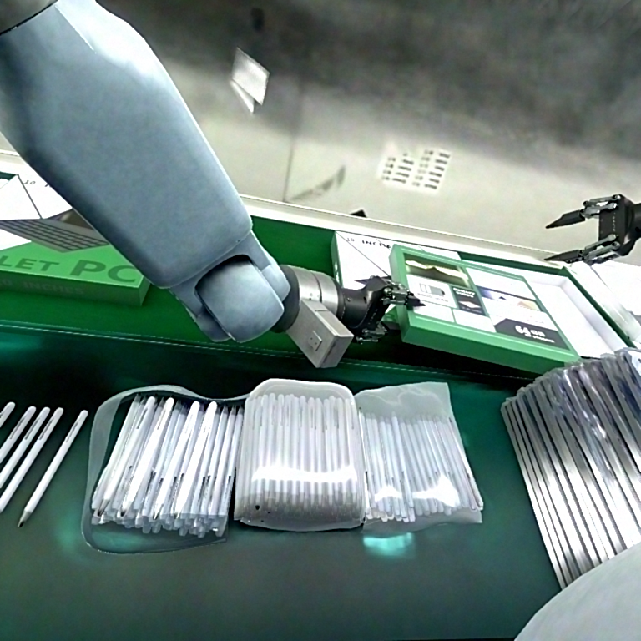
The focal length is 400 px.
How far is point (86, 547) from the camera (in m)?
0.376
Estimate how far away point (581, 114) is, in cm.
78.5
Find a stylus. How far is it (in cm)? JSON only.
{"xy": [30, 507], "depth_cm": 38.0}
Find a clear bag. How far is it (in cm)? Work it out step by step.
Location: (302, 472)
Edges: (298, 531), (306, 381)
Size in pixels = sqrt((306 - 298)^2 + (531 - 381)^2) = 150 px
Actual size: about 15.7 cm
Depth = focal length * actual size / size in pixels = 400 * 15.7 / 150 = 41.9 cm
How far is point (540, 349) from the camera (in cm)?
57.1
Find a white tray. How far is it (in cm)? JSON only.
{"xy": [632, 330], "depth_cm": 74.8}
